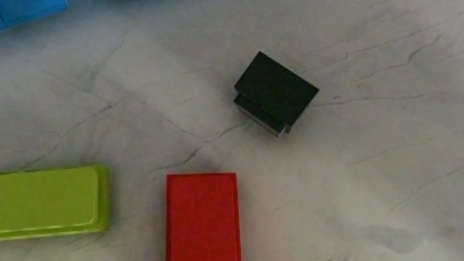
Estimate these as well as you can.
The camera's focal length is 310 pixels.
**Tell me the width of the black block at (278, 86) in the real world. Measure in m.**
0.032 meters

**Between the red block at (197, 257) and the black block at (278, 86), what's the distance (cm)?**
8.1 centimeters

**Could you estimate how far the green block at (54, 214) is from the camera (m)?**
0.140 meters

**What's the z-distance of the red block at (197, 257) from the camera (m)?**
0.124 meters

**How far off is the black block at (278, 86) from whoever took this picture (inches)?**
5.3 inches

